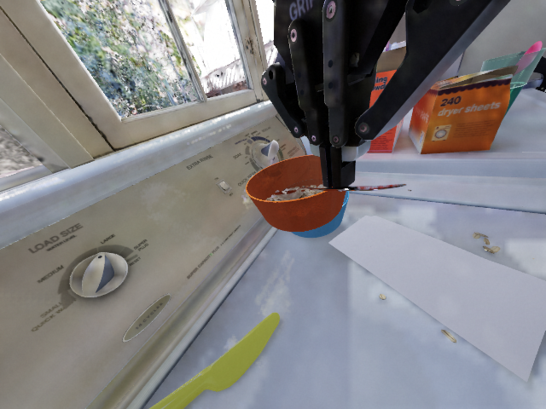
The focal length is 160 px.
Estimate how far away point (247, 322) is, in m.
0.179
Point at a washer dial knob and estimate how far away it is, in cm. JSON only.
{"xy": [270, 149], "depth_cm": 30.1}
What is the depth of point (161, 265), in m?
0.186
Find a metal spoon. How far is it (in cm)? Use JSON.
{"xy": [295, 195], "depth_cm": 18.7}
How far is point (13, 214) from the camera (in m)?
0.129
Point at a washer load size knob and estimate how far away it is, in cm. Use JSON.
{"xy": [95, 275], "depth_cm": 13.8}
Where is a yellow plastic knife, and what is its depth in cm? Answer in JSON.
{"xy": [230, 360], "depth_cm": 15.3}
